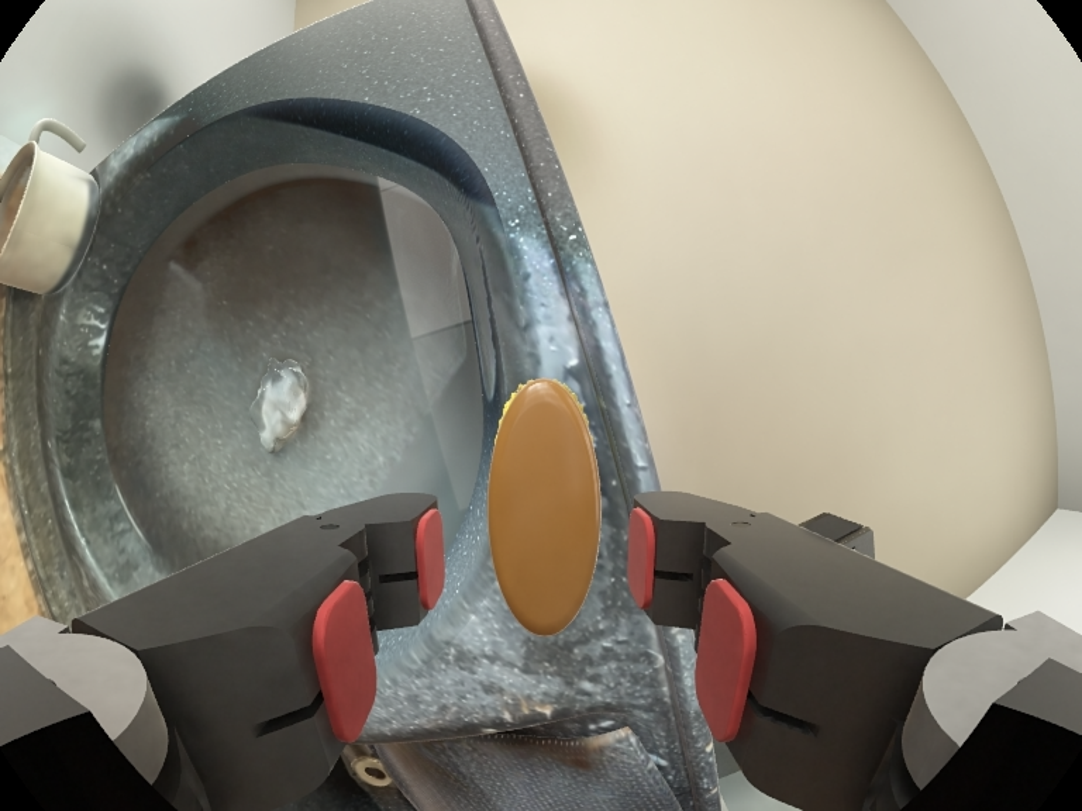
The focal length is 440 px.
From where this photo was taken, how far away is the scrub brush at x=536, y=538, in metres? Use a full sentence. From the lens, the scrub brush at x=536, y=538 is about 0.208 metres away.
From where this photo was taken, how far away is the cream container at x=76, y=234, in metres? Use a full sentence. From the lens, the cream container at x=76, y=234 is about 0.227 metres away.
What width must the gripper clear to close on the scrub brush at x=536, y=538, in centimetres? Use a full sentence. The real-world width of the scrub brush at x=536, y=538 is close to 5.6 centimetres.
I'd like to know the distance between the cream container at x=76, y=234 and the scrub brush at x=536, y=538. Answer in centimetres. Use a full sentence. A string stretched from the cream container at x=76, y=234 to the scrub brush at x=536, y=538 would measure 49.3 centimetres.
